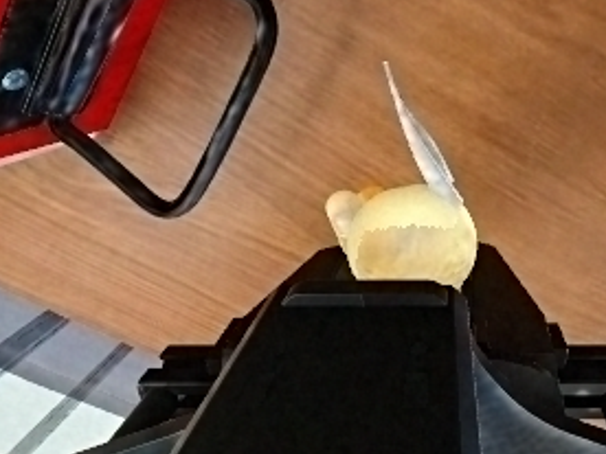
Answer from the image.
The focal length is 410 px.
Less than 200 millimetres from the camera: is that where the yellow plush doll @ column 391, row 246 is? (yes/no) Yes.
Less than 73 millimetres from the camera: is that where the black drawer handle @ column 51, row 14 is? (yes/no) No.
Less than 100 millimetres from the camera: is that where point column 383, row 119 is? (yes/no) No.
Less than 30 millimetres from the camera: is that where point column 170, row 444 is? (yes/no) No.
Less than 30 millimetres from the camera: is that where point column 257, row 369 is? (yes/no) No.
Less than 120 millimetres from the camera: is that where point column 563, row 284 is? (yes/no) No.
